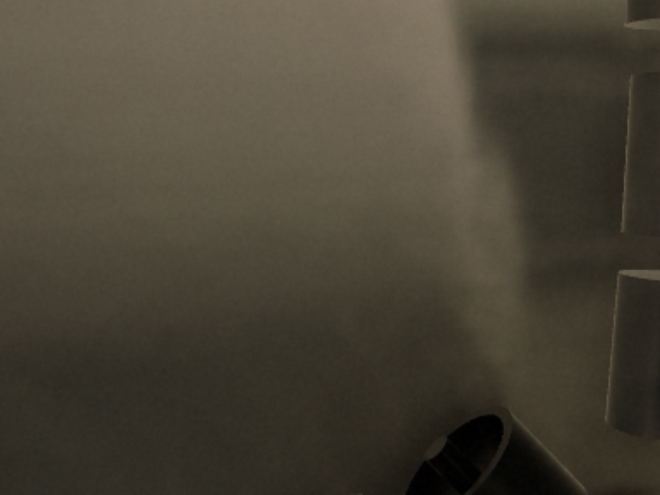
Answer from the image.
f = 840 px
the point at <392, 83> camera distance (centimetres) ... 14.9
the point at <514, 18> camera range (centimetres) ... 15.7
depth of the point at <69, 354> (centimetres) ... 13.2
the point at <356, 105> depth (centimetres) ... 14.7
